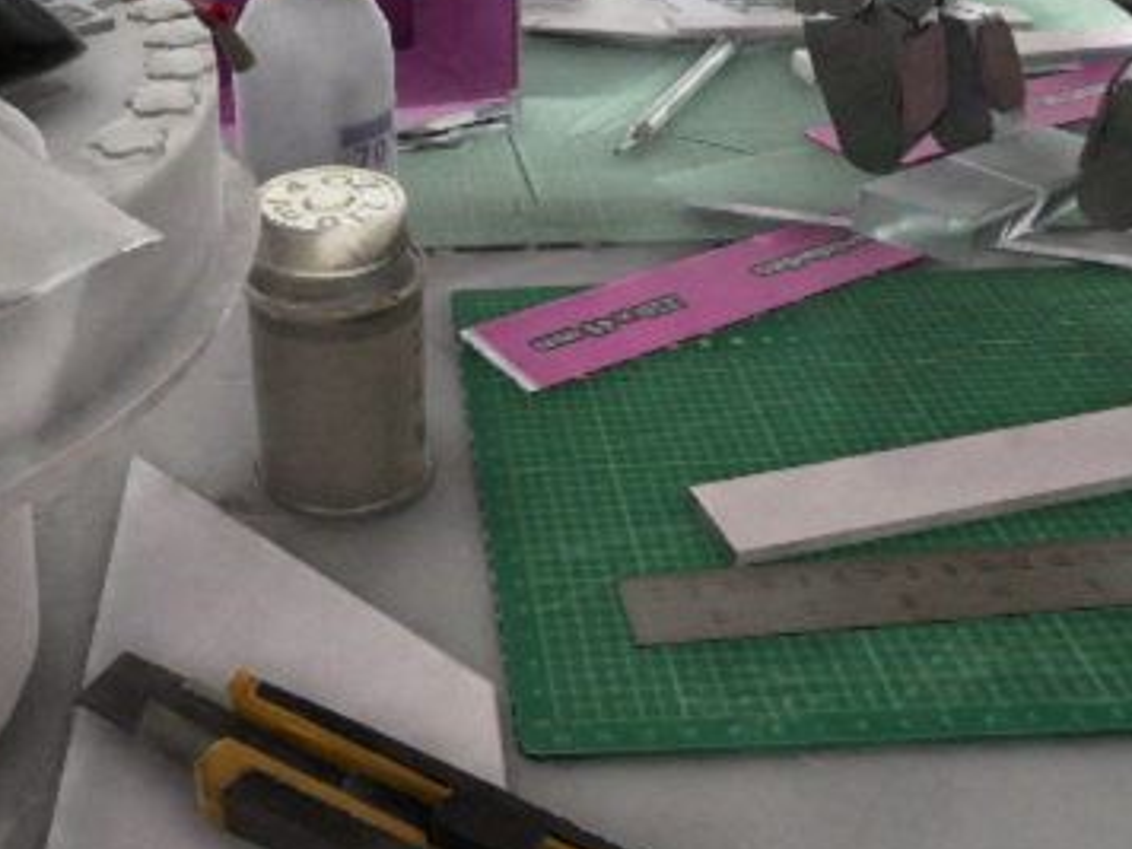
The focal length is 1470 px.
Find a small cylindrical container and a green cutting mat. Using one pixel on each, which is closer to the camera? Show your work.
Small cylindrical container: at (364, 446), depth ≈ 41.9 cm
Green cutting mat: at (678, 427), depth ≈ 46.1 cm
Comparison: 41.9 < 46.1
Closer to the camera: small cylindrical container
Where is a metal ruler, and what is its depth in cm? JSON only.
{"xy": [701, 605], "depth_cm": 38.5}
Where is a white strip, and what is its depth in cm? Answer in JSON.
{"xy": [1111, 459], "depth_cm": 43.0}
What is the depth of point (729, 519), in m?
0.411
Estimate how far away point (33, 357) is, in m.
0.246
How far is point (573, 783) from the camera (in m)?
0.339
